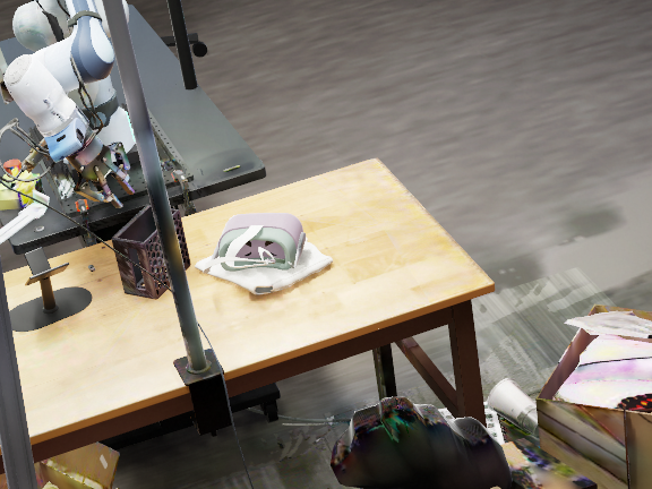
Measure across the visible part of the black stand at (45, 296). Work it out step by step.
Physical size ≈ 15.1 cm
Opposite edges: (28, 252), (56, 322)
Size in pixels = √((56 - 28)² + (322 - 252)²) = 75 px
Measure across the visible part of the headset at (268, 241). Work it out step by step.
Physical size ≈ 17.6 cm
Opposite edges: (217, 243), (305, 240)
Size in pixels = √((305 - 217)² + (243 - 240)²) = 88 px
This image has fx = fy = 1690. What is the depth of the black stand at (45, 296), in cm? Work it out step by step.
Distance from the camera = focal length · physical size / size in pixels = 1690 · 15.1 / 75 = 340.3 cm
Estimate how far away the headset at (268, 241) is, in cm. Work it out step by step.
Distance from the camera = focal length · physical size / size in pixels = 1690 · 17.6 / 88 = 338.0 cm
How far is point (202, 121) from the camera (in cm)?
407.3
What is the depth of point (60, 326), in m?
3.35
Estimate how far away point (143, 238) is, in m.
3.42
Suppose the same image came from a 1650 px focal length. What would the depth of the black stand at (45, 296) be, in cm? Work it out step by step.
Distance from the camera = focal length · physical size / size in pixels = 1650 · 15.1 / 75 = 332.2 cm
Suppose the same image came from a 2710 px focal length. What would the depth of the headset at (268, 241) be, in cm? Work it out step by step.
Distance from the camera = focal length · physical size / size in pixels = 2710 · 17.6 / 88 = 542.0 cm
